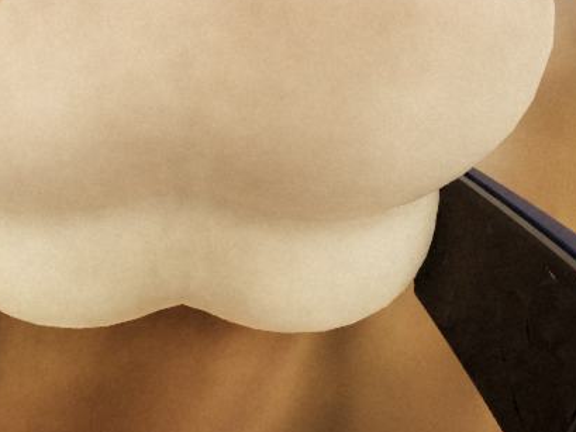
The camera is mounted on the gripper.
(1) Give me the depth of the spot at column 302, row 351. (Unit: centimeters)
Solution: 13.6 cm
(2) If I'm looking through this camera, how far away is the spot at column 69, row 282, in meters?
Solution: 0.069 m
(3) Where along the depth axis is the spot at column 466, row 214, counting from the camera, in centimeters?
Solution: 7.8 cm
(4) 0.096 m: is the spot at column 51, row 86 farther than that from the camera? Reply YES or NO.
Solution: NO
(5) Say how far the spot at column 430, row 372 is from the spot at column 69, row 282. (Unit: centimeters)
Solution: 10.6 cm
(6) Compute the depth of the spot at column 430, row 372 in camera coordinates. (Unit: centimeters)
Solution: 13.9 cm
